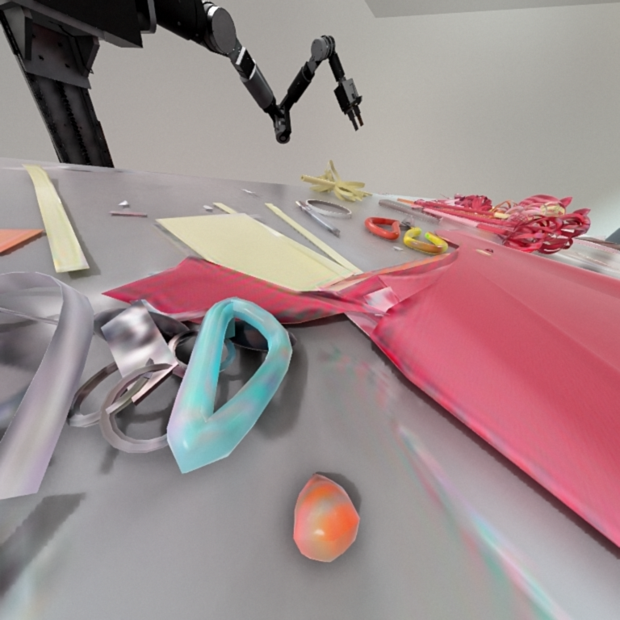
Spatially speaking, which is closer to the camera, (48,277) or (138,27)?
(48,277)

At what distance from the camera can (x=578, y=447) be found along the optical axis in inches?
2.87

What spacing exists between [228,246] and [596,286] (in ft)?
1.657

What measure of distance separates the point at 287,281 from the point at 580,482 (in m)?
0.146

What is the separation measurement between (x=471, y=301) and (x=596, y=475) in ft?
0.347

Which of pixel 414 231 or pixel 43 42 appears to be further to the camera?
pixel 43 42

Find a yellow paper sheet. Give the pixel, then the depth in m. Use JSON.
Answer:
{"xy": [244, 234], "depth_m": 0.190}

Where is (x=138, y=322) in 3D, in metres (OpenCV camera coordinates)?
(-0.061, 0.004, 0.072)

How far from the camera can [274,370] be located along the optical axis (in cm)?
6.0

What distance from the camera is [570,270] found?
1.103 ft

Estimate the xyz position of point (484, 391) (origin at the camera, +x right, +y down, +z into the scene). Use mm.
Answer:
(72, 33, 83)

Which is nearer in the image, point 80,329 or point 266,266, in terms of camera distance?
point 80,329

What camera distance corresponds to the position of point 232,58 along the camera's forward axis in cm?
77.0

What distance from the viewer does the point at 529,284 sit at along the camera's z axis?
0.701 ft

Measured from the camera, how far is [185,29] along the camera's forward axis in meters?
0.665

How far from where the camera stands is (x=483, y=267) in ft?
0.747

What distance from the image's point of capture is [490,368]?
3.75 inches

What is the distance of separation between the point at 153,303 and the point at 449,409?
0.133m

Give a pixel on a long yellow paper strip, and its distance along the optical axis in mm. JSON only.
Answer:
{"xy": [69, 248], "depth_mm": 118}
